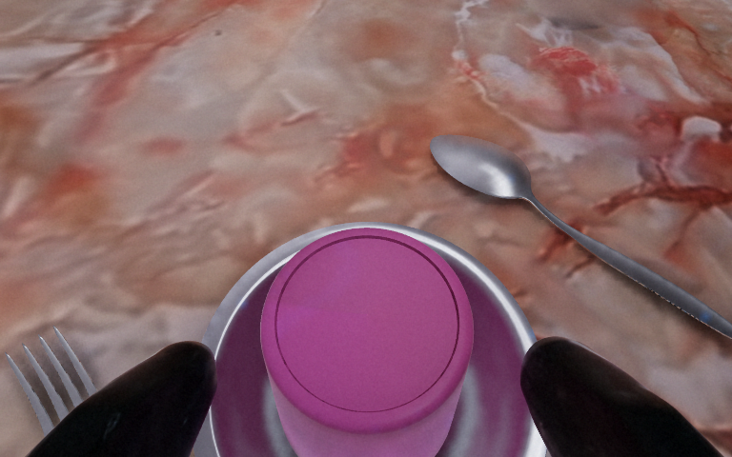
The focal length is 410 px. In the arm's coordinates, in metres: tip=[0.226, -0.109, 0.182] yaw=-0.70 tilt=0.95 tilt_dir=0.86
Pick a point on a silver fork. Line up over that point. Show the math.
Silver fork: at (34, 402)
Where the gripper would land: (362, 414)
Gap right in the picture ≈ -0.139 m
Gap up in the picture ≈ 0.003 m
Picture right, in the arm's axes = (cos(yaw), sin(yaw)) = (cos(-0.70), sin(-0.70)) = (0.765, -0.644)
Picture up, in the arm's axes = (-sin(yaw), cos(yaw)) = (0.644, 0.765)
Move = gap right × picture right + gap up × picture up = -0.139 × (0.765, -0.644) + 0.003 × (0.644, 0.765) = (-0.104, 0.092) m
New position = tip + move = (0.226, -0.109) + (-0.104, 0.092) = (0.122, -0.017) m
Length of the move = √((-0.104)² + 0.092²) = 0.139 m
Lined up before moving (within 0.02 m)? 0.139 ≥ 0.02, so no
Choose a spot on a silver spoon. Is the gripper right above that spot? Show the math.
Silver spoon: at (469, 161)
Where the gripper would land: (362, 414)
Gap right in the picture ≈ 0.063 m
Gap up in the picture ≈ 0.138 m
Picture right, in the arm's axes = (cos(yaw), sin(yaw)) = (cos(-0.70), sin(-0.70)) = (0.765, -0.644)
Picture up, in the arm's axes = (-sin(yaw), cos(yaw)) = (0.644, 0.765)
Move = gap right × picture right + gap up × picture up = 0.063 × (0.765, -0.644) + 0.138 × (0.644, 0.765) = (0.137, 0.065) m
New position = tip + move = (0.226, -0.109) + (0.137, 0.065) = (0.363, -0.044) m
Length of the move = √(0.137² + 0.065²) = 0.152 m
Lined up (within 0.02 m)? 0.152 ≥ 0.02, so no
